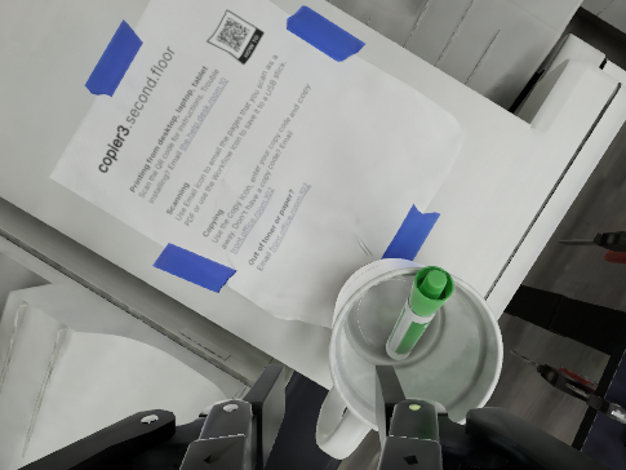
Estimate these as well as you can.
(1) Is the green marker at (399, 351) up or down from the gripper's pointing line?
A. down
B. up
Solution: A. down
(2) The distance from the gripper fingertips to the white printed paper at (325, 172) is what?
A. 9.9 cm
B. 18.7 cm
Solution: B. 18.7 cm
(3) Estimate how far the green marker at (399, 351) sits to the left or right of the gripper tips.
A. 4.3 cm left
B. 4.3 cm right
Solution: B. 4.3 cm right
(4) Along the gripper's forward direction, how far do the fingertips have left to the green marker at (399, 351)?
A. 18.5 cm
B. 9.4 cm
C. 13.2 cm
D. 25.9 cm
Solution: B. 9.4 cm
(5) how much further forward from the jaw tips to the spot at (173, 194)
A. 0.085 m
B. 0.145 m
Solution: B. 0.145 m
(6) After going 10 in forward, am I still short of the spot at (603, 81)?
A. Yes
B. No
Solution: B. No
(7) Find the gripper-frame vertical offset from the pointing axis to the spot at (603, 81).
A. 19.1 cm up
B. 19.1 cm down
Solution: A. 19.1 cm up
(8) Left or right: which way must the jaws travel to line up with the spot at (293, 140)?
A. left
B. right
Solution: A. left
